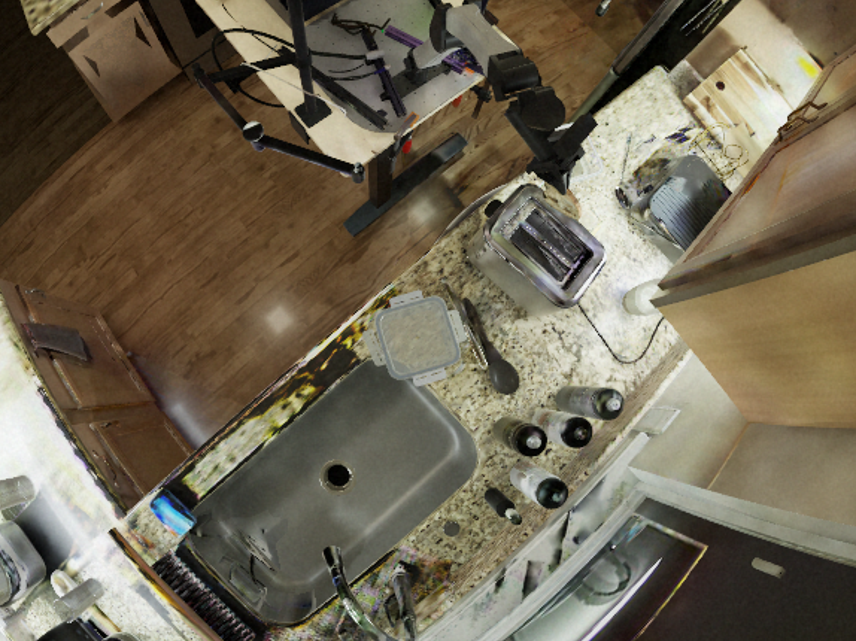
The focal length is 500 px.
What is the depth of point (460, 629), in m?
0.82
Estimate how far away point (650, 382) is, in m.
1.20
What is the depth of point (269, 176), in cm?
205.4
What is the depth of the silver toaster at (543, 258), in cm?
111.2
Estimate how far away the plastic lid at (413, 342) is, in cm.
117.0
